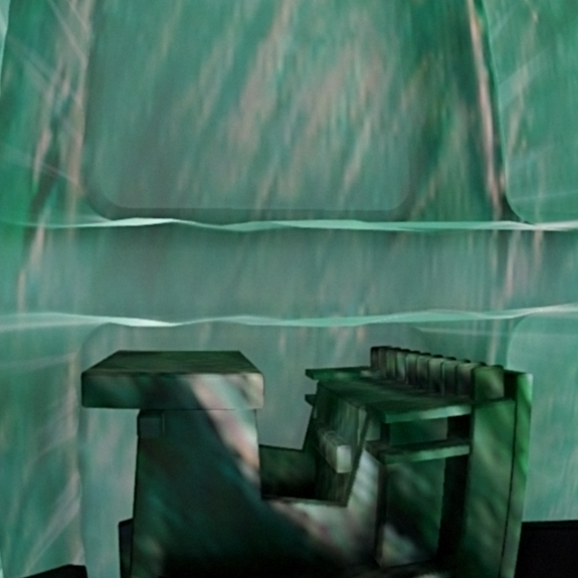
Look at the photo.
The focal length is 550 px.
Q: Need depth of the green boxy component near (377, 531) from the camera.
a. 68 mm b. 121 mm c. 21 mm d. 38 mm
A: a
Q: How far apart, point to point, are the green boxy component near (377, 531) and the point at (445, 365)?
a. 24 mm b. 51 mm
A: a
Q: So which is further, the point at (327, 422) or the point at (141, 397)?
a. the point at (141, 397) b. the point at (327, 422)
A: b
